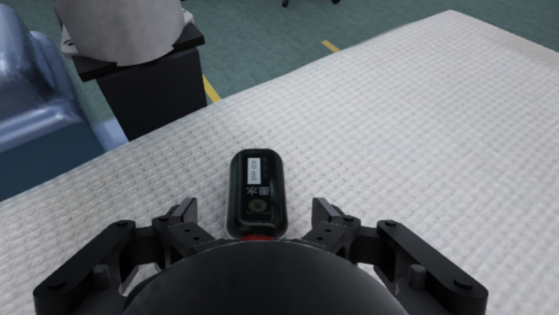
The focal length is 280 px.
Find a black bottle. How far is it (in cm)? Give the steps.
Position in the image: (262, 208)
Edge pixels: (227, 193), (285, 193)
Size in pixels = 285 - 227 = 58 px
Real size ≈ 4.7 cm
Distance from the camera = focal length · real size / size in pixels = 280 · 4.7 / 58 = 22.7 cm
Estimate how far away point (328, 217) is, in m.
0.147
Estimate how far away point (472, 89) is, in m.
0.340
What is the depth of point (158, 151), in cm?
27.9
